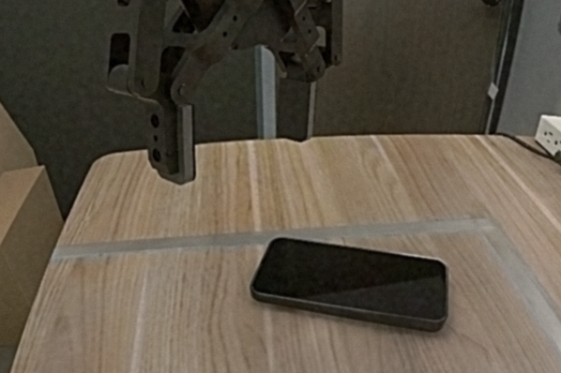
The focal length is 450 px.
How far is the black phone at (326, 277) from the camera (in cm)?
38.5
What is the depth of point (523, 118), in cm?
165.2
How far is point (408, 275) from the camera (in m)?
0.38
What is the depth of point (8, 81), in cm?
148.1
